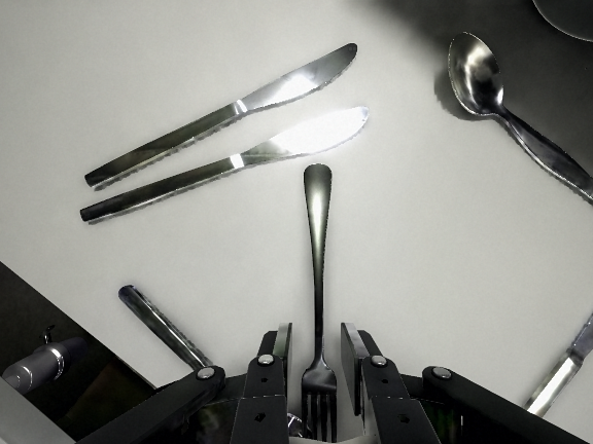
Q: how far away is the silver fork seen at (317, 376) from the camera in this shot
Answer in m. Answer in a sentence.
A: The silver fork seen at (317, 376) has a depth from the camera of 0.165 m.
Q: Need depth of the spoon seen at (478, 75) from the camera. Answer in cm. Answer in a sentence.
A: The spoon seen at (478, 75) is at a depth of 16.4 cm.
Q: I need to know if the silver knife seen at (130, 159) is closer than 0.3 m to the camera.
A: yes
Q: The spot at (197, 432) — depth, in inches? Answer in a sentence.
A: Looking through the camera, the spot at (197, 432) is about 2.9 in away.
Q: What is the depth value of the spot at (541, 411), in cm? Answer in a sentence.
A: The z-distance from the camera to the spot at (541, 411) is 15.8 cm.
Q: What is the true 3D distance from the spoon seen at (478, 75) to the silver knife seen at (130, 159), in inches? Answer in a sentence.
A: The spoon seen at (478, 75) and the silver knife seen at (130, 159) sit about 9.9 in from each other.
